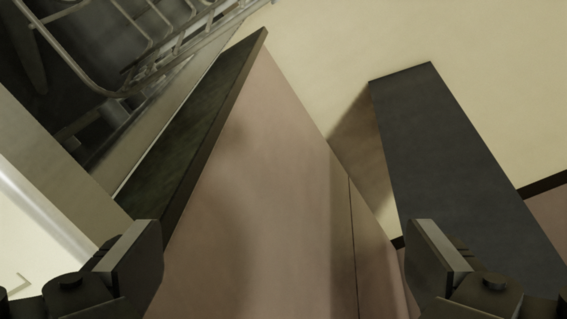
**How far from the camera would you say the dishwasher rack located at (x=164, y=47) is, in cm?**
42.6 cm

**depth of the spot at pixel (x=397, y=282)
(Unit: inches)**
39.5 in

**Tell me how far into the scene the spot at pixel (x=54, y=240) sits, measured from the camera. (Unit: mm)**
195 mm

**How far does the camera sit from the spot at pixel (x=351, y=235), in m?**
0.852 m

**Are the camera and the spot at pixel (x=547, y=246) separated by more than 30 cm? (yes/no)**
yes

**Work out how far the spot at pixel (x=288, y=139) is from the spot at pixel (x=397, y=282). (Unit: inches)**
18.1 in

